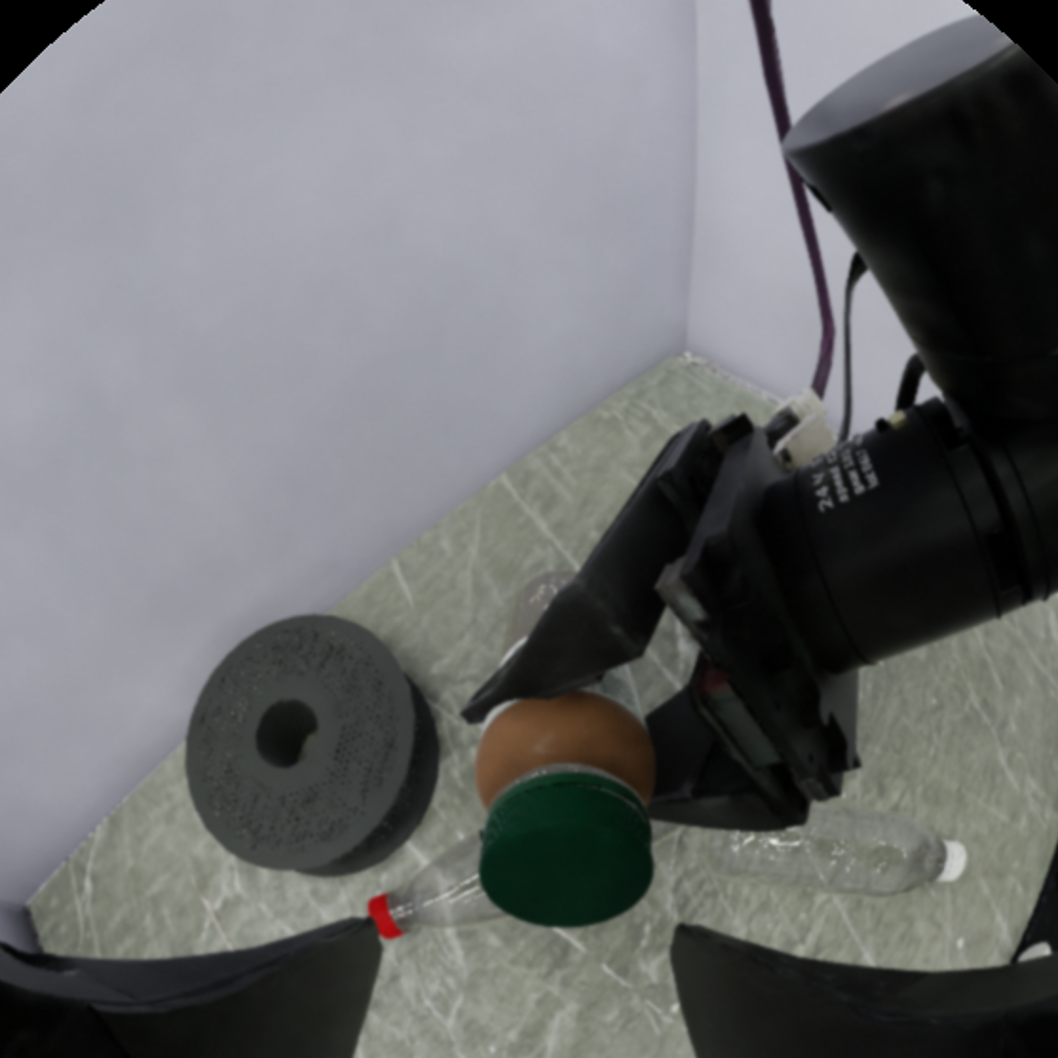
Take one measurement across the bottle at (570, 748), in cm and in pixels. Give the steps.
Physical size ≈ 4.8 cm
Edges: (478, 742), (654, 754)
Apparent size = √((654 − 478)² + (754 − 742)²) = 176 px
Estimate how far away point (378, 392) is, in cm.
38.8
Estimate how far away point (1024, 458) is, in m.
0.061
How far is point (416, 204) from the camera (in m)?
0.297
